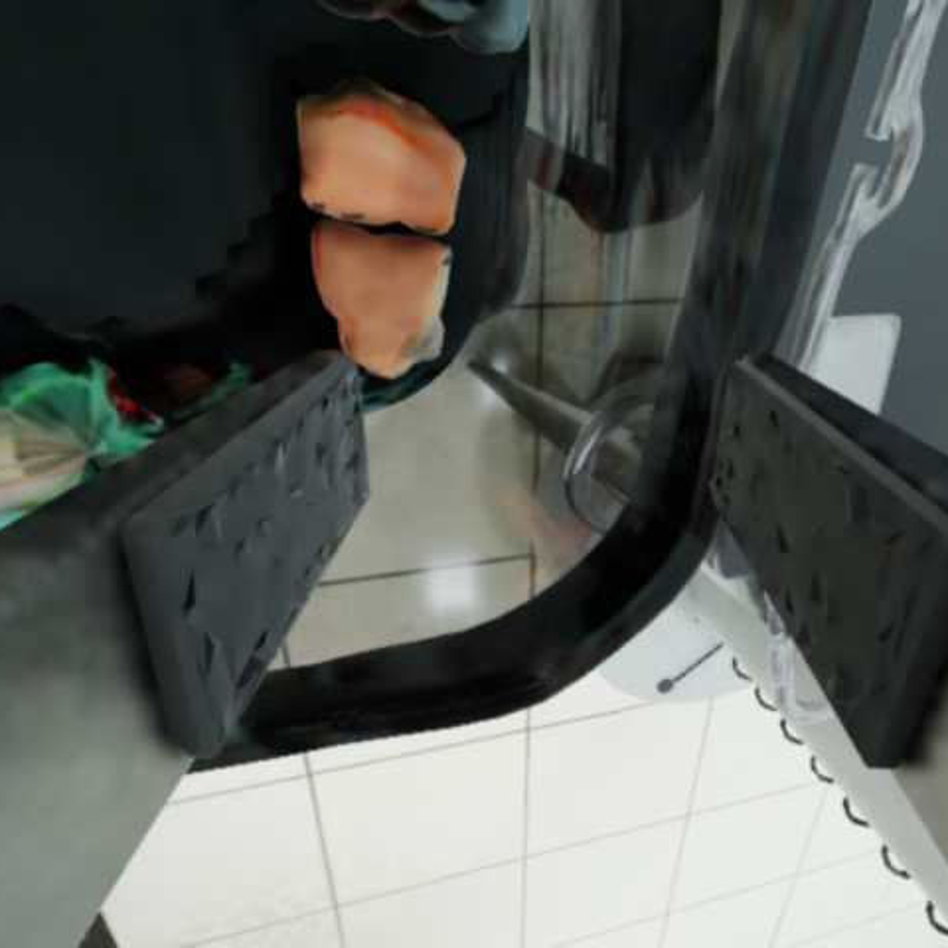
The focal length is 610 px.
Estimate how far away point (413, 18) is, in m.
0.24
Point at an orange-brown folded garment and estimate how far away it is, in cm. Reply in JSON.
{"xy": [386, 322], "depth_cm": 30.1}
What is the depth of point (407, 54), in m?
0.28
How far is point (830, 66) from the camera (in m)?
0.12
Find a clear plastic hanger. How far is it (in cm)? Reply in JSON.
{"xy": [834, 358], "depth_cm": 27.4}
